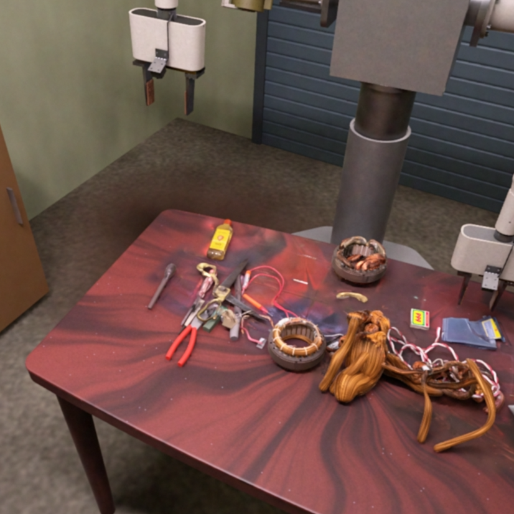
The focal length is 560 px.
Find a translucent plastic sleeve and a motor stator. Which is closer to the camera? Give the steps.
Translucent plastic sleeve: at (452, 330), depth ≈ 122.6 cm
Motor stator: at (355, 245), depth ≈ 136.9 cm
Depths: 122.6 < 136.9
Answer: translucent plastic sleeve
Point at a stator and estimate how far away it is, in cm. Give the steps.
Position in the image: (315, 334)
Endpoints: (269, 334), (324, 353)
Span in pixels = √((324 − 269)² + (353 − 334)²) = 58 px
Physical span ≈ 12.0 cm
Distance from the camera = focal length × physical span / span in pixels = 560 × 12.0 / 58 = 115.9 cm
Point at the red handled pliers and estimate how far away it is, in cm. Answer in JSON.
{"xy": [195, 327], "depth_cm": 121.8}
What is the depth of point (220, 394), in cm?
110.8
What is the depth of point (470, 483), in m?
0.979
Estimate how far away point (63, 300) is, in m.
2.316
